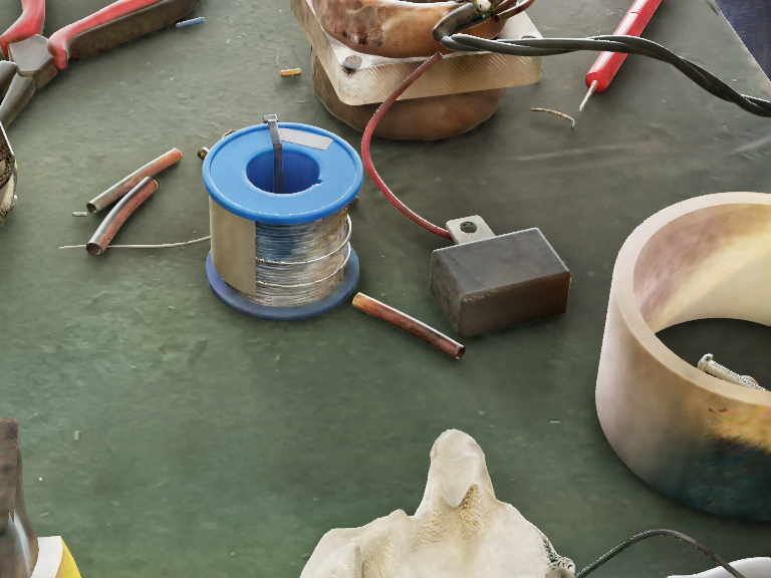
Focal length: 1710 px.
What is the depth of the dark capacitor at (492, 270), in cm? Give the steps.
Actual span ≈ 4.1 cm
Edge pixels: (429, 285), (557, 255)
Span in pixels = √((557 − 429)² + (285 − 255)²) = 131 px
Distance = focal length × actual span / span in pixels = 1710 × 4.1 / 131 = 53.5 cm
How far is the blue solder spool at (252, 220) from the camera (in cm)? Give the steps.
Actual span ≈ 6.0 cm
Edge pixels: (216, 296), (300, 123)
Span in pixels = √((300 − 216)² + (296 − 123)²) = 192 px
Distance = focal length × actual span / span in pixels = 1710 × 6.0 / 192 = 53.4 cm
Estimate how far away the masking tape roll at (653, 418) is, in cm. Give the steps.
Actual span ≈ 8.9 cm
Edge pixels: (683, 200), (683, 503)
Span in pixels = 503 − 200 = 303 px
Distance = focal length × actual span / span in pixels = 1710 × 8.9 / 303 = 50.2 cm
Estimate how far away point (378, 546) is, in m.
0.411
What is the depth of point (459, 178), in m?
0.584
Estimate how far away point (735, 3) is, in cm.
194.8
